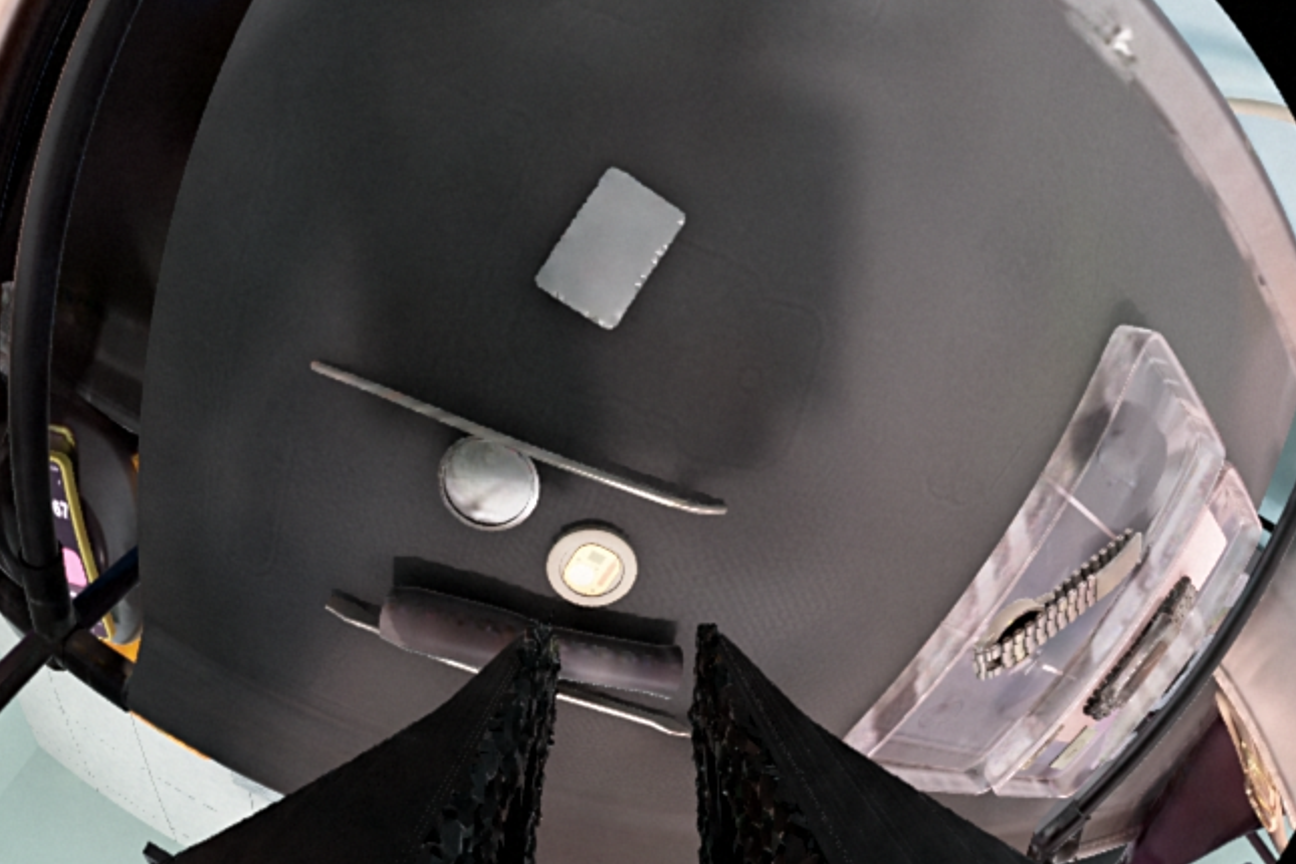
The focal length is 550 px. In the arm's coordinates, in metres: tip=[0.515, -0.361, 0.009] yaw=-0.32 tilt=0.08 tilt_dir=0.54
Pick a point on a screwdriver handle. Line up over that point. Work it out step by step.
Screwdriver handle: pixel (473, 621)
Where the gripper would land: (618, 549)
Offset right in the picture ~ -0.035 m
Offset up in the picture ~ -0.017 m
Picture right, in the arm's axes = (cos(yaw), sin(yaw)) = (cos(-0.32), sin(-0.32)) = (0.949, -0.315)
Picture up, in the arm's axes = (-sin(yaw), cos(yaw)) = (0.315, 0.949)
Move = offset right * picture right + offset up * picture up = -0.035 * (0.949, -0.315) + (-0.017) * (0.315, 0.949) = (-0.039, -0.005) m
New position = tip + move = (0.515, -0.361) + (-0.039, -0.005) = (0.476, -0.366) m
Distance to move = sqrt((-0.039)**2 + (-0.005)**2) = 0.039 m
Lined up before moving (within 0.02 m)? 0.039 >= 0.02, so no
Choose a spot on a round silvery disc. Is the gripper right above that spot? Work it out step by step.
Round silvery disc: pixel (479, 481)
Where the gripper would land: (618, 549)
Offset right in the picture ~ -0.033 m
Offset up in the picture ~ 0.015 m
Picture right, in the arm's axes = (cos(yaw), sin(yaw)) = (cos(-0.32), sin(-0.32)) = (0.949, -0.315)
Picture up, in the arm's axes = (-sin(yaw), cos(yaw)) = (0.315, 0.949)
Move = offset right * picture right + offset up * picture up = -0.033 * (0.949, -0.315) + 0.015 * (0.315, 0.949) = (-0.027, 0.025) m
New position = tip + move = (0.515, -0.361) + (-0.027, 0.025) = (0.488, -0.336) m
Distance to move = sqrt((-0.027)**2 + 0.025**2) = 0.037 m
Lined up (within 0.02 m)? 0.037 >= 0.02, so no
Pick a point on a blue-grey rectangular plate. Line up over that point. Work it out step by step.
Blue-grey rectangular plate: pixel (601, 248)
Where the gripper would land: (618, 549)
Offset right in the picture ~ -0.006 m
Offset up in the picture ~ 0.069 m
Picture right, in the arm's axes = (cos(yaw), sin(yaw)) = (cos(-0.32), sin(-0.32)) = (0.949, -0.315)
Picture up, in the arm's axes = (-sin(yaw), cos(yaw)) = (0.315, 0.949)
Move = offset right * picture right + offset up * picture up = -0.006 * (0.949, -0.315) + 0.069 * (0.315, 0.949) = (0.016, 0.067) m
New position = tip + move = (0.515, -0.361) + (0.016, 0.067) = (0.531, -0.294) m
Distance to move = sqrt(0.016**2 + 0.067**2) = 0.069 m
Lined up before moving (within 0.02 m)? 0.069 >= 0.02, so no
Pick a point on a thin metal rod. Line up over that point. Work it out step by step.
Thin metal rod: pixel (426, 410)
Where the gripper would land: (618, 549)
Offset right in the picture ~ -0.044 m
Offset up in the picture ~ 0.033 m
Picture right, in the arm's axes = (cos(yaw), sin(yaw)) = (cos(-0.32), sin(-0.32)) = (0.949, -0.315)
Picture up, in the arm's axes = (-sin(yaw), cos(yaw)) = (0.315, 0.949)
Move = offset right * picture right + offset up * picture up = -0.044 * (0.949, -0.315) + 0.033 * (0.315, 0.949) = (-0.031, 0.045) m
New position = tip + move = (0.515, -0.361) + (-0.031, 0.045) = (0.484, -0.316) m
Distance to move = sqrt((-0.031)**2 + 0.045**2) = 0.055 m
Lined up before moving (within 0.02 m)? 0.055 >= 0.02, so no
